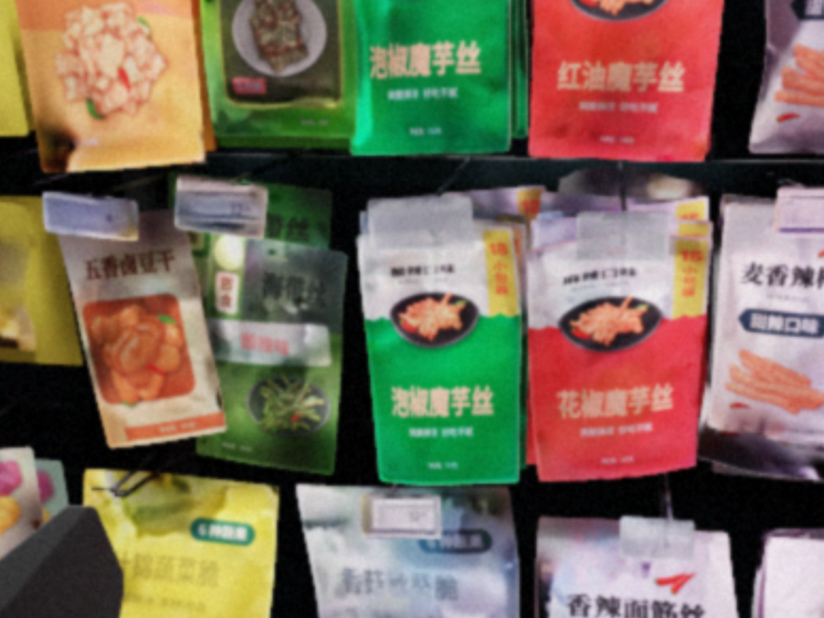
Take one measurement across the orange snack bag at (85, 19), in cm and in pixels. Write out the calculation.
Real span ≈ 16.9 cm
Edge pixels: (19, 26), (191, 9)
Span in the image = sqrt((191 - 19)^2 + (26 - 9)^2) = 173 px
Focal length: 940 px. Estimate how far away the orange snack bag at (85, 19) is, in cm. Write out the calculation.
Depth = focal length * real span / span in the image = 940 * 16.9 / 173 = 91.8 cm
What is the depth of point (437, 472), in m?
1.026
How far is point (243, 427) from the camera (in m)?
1.114
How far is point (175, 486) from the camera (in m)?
1.170
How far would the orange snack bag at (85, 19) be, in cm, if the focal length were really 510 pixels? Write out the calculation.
Depth = focal length * real span / span in the image = 510 * 16.9 / 173 = 49.8 cm
